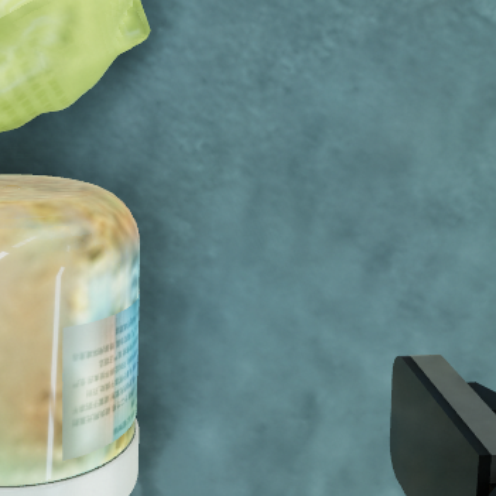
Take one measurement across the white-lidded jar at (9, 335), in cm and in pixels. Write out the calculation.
True span ≈ 7.7 cm
Edge pixels: (9, 175), (9, 486)
Span in pixels = 486 - 175 = 311 px
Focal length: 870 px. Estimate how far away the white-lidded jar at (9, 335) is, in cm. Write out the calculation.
Distance = focal length · true span / span in pixels = 870 · 7.7 / 311 = 21.5 cm
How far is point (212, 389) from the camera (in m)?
0.27
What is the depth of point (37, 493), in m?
0.20
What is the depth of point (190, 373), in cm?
26.7
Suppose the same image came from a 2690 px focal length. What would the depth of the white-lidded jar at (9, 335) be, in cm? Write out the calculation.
Distance = focal length · true span / span in pixels = 2690 · 7.7 / 311 = 66.6 cm
